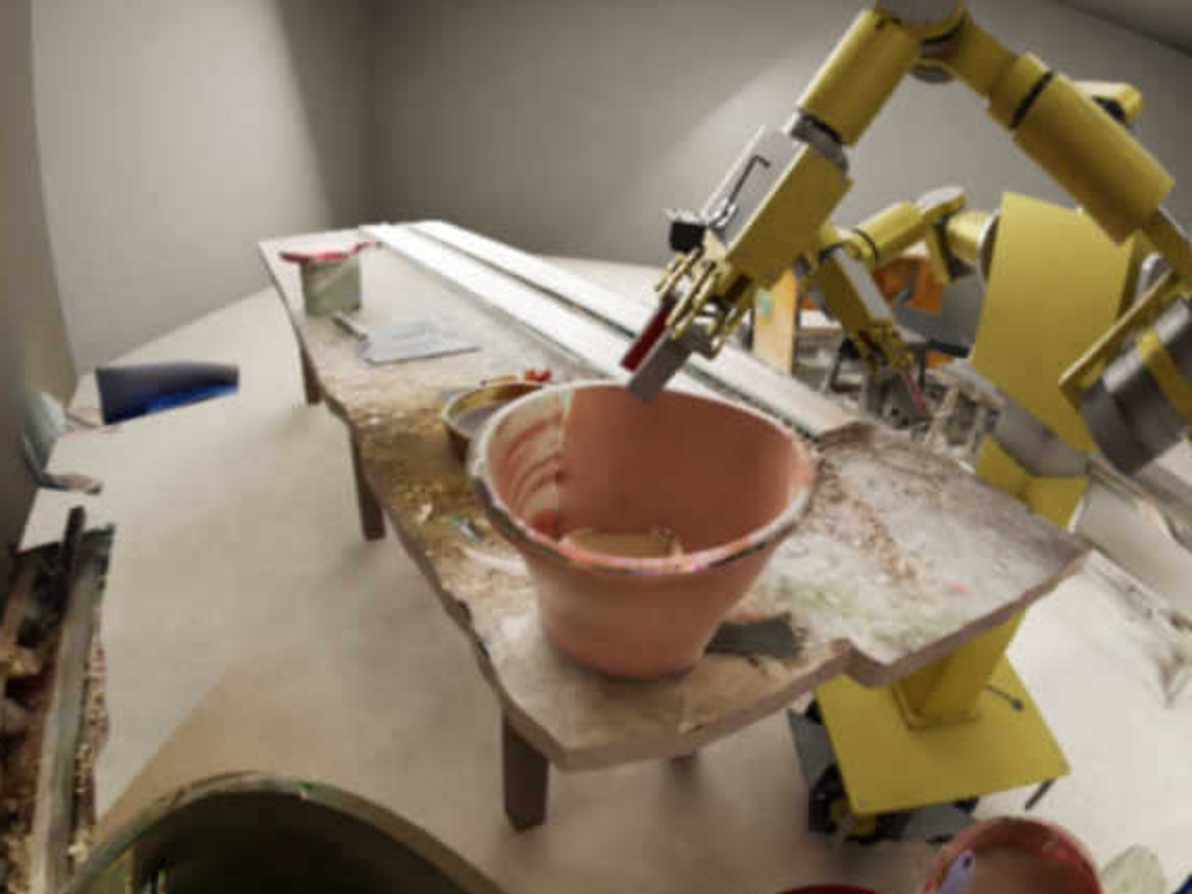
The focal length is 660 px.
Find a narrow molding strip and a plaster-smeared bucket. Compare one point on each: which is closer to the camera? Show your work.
Narrow molding strip: pixel (582, 344), depth ≈ 119.7 cm
Plaster-smeared bucket: pixel (569, 474), depth ≈ 62.7 cm
Depths: 62.7 < 119.7
Answer: plaster-smeared bucket
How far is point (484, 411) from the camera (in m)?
0.938
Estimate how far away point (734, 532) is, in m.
0.570
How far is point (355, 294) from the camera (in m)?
1.459
